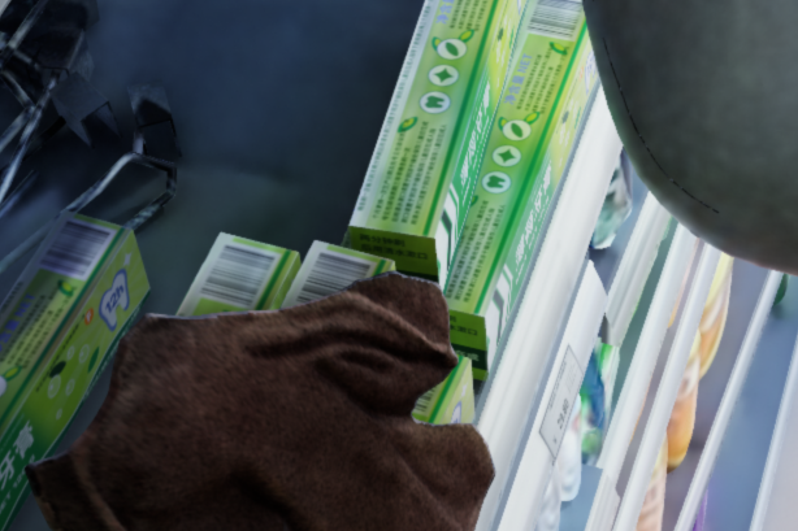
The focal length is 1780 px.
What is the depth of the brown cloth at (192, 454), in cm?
62.1
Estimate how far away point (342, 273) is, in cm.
66.5
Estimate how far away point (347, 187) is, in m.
0.810
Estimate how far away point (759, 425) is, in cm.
217.6
